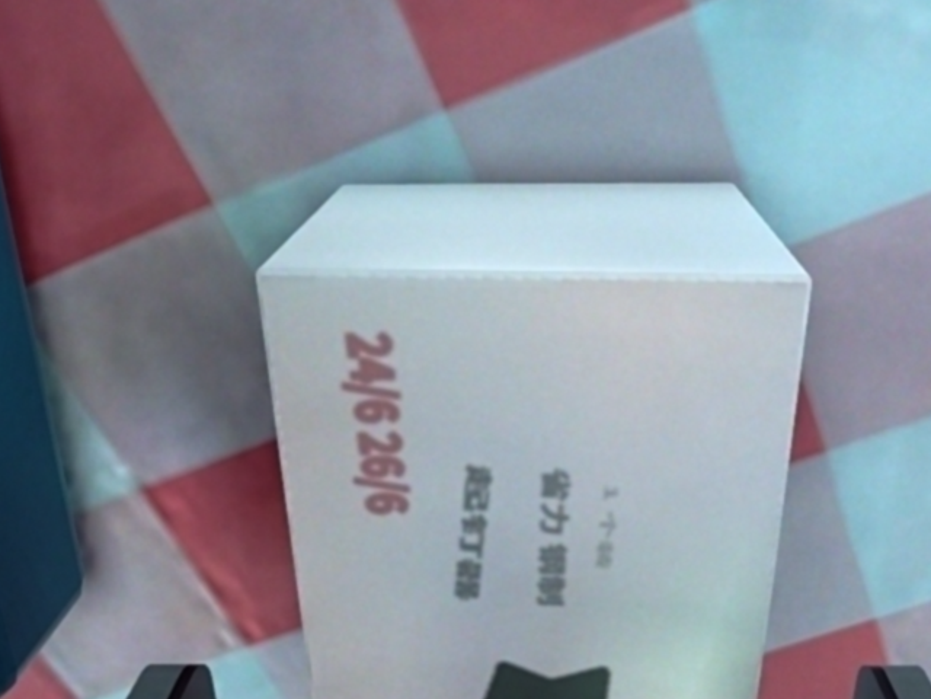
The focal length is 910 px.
Lining the jaws up with the point at (761,5) requires a translation of 1 inch to the right and 3 inches up.
The fingertips would draw even with the point at (841,93) after a forward move of 2 inches.
The fingertips would draw even with the point at (784,673) after a forward move of 2 inches.
Aiming the tool tip at the point at (841,93) without moving forward requires 2 inches to the right and 3 inches up.
Projected onto the approach axis, the distance from the fingertips to the point at (761,5) comes to 2 inches.
